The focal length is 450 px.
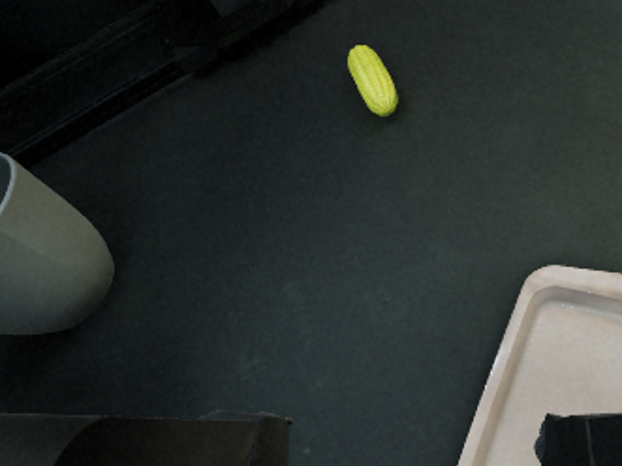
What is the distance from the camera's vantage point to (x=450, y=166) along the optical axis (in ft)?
1.08

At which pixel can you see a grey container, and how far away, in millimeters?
(23, 245), 359 millimeters

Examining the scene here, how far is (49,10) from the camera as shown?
0.74 m

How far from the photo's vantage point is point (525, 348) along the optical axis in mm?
231

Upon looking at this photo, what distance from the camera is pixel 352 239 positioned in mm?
336

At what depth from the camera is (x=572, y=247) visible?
0.25 metres

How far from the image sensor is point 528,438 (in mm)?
208

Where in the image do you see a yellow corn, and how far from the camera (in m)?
(376,89), 0.370 m

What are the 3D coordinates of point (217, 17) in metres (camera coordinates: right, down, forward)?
(-0.081, -0.234, 0.545)

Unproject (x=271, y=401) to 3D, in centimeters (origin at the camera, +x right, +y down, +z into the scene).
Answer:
(-1.4, 11.0, 29.8)

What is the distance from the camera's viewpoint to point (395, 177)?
34.8 cm

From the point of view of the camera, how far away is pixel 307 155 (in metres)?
0.41
